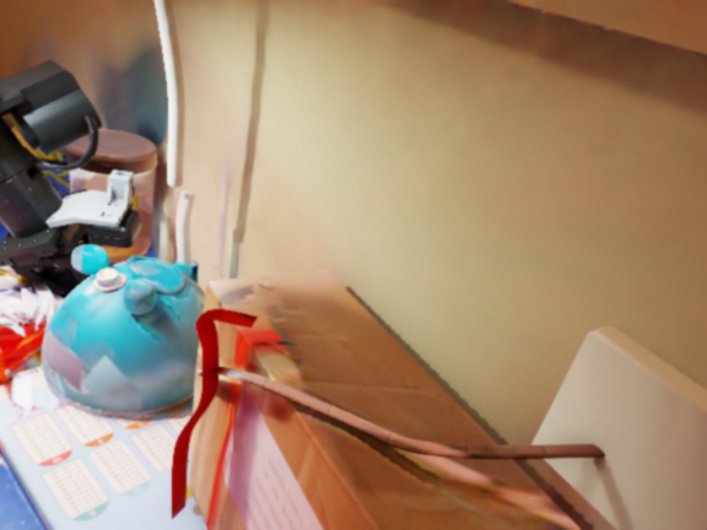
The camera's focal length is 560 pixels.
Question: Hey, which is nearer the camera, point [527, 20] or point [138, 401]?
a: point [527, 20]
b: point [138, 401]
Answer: a: point [527, 20]

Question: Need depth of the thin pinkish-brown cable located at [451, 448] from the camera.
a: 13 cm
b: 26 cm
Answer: b: 26 cm

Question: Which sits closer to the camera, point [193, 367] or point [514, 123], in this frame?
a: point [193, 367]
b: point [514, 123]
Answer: b: point [514, 123]

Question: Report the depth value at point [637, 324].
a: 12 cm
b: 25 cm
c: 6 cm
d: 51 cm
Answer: b: 25 cm

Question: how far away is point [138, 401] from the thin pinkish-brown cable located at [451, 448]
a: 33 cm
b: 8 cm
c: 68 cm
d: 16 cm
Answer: a: 33 cm

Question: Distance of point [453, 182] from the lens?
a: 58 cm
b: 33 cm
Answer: b: 33 cm

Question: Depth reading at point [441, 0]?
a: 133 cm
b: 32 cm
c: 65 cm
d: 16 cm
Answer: b: 32 cm

